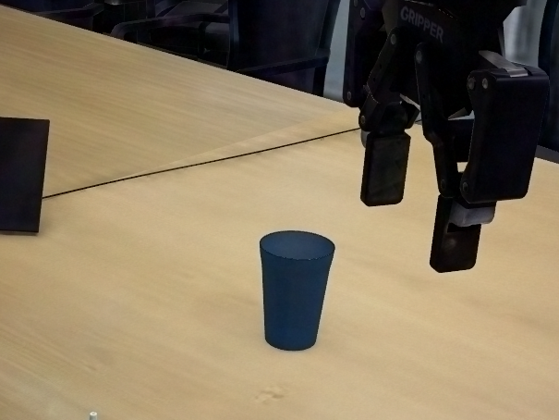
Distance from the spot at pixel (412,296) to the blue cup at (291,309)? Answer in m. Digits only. 0.24
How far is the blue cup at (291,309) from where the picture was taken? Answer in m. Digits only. 1.47
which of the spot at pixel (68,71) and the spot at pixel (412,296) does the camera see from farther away spot at pixel (68,71)
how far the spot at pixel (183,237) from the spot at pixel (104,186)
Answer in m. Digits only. 0.22
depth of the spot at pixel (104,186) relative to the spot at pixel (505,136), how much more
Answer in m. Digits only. 1.41
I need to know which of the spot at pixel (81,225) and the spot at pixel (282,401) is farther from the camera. spot at pixel (81,225)
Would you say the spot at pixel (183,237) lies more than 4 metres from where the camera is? no
